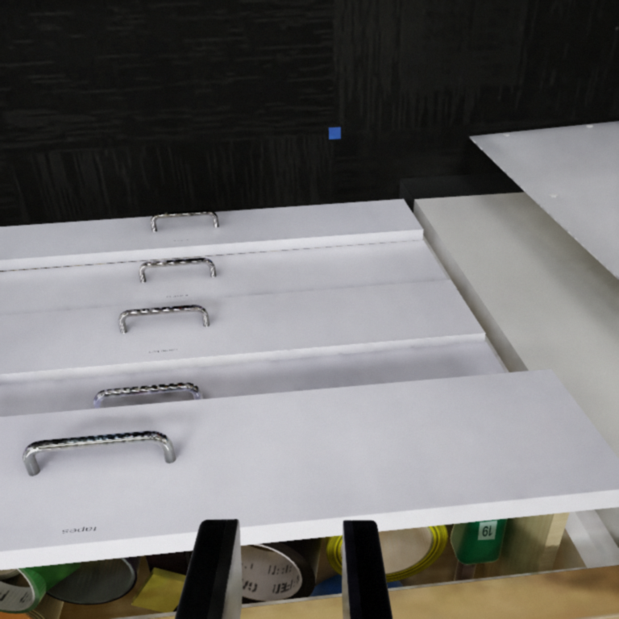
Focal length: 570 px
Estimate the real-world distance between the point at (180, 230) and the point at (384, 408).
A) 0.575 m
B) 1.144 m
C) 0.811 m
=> A
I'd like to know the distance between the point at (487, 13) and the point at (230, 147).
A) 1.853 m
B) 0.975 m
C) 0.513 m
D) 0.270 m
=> C
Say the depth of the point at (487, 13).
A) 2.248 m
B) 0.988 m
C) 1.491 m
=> B
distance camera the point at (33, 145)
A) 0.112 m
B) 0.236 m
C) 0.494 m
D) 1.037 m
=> D
